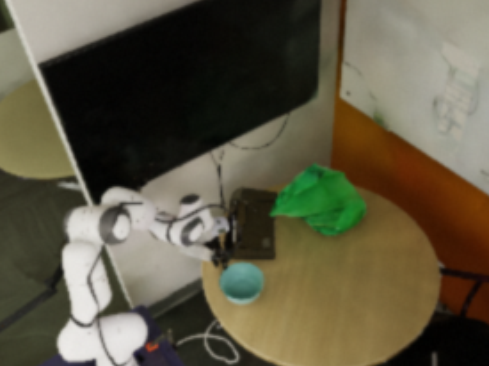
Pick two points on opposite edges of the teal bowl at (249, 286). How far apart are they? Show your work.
True size ≈ 17.1 cm
Edge pixels: (218, 283), (263, 283)
Size in pixels = 263 − 218 = 45 px
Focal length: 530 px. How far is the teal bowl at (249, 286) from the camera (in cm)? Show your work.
Distance from the camera = focal length × true size / size in pixels = 530 × 17.1 / 45 = 201.4 cm
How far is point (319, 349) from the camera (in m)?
1.834
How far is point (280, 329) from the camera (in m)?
1.905
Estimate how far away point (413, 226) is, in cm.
215.4
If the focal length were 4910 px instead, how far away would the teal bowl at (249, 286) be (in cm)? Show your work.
Distance from the camera = focal length × true size / size in pixels = 4910 × 17.1 / 45 = 1865.8 cm
